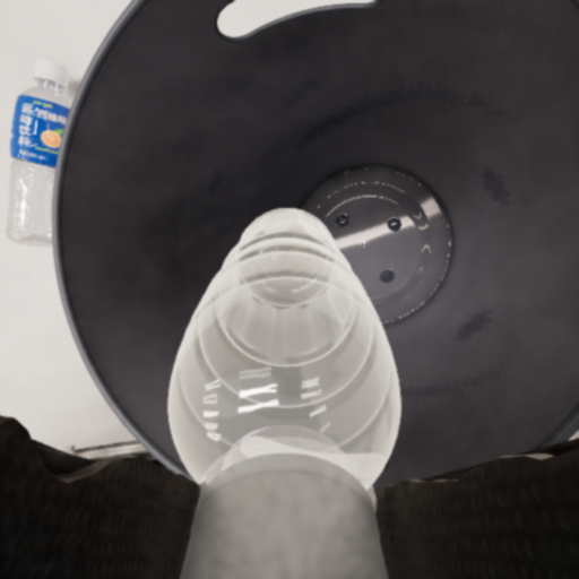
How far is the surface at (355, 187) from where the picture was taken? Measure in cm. 33.7
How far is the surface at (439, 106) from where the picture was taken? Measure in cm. 17.6
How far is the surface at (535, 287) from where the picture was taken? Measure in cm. 13.7
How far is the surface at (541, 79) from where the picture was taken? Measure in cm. 10.8
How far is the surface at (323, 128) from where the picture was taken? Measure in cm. 24.2
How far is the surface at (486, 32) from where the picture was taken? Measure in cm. 11.3
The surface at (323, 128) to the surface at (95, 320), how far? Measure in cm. 18.8
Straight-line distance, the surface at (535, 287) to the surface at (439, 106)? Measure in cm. 10.1
